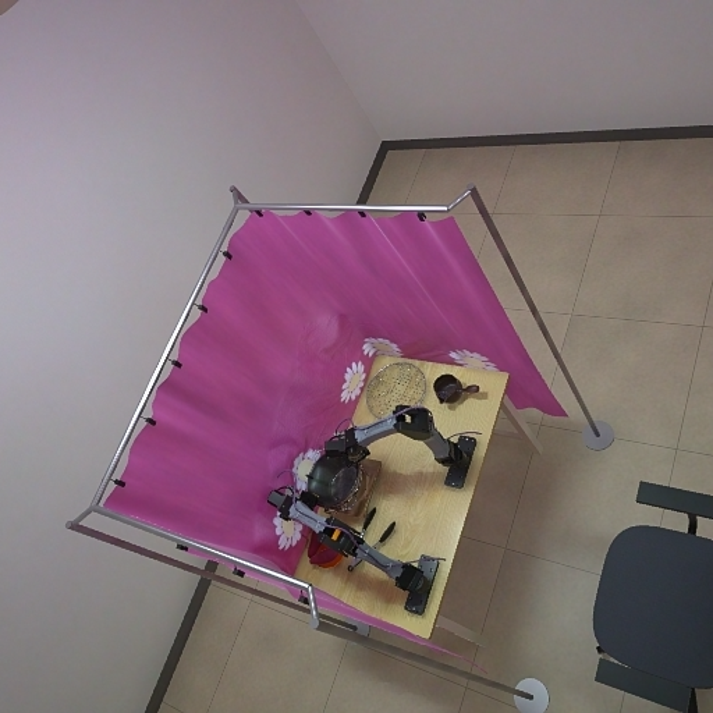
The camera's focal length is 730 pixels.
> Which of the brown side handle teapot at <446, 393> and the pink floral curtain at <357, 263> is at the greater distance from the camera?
brown side handle teapot
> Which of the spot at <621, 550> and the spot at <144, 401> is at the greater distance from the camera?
spot at <621, 550>
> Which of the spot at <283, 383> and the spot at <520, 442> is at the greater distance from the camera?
spot at <520, 442>
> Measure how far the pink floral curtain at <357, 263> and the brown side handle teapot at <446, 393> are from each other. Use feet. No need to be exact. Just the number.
2
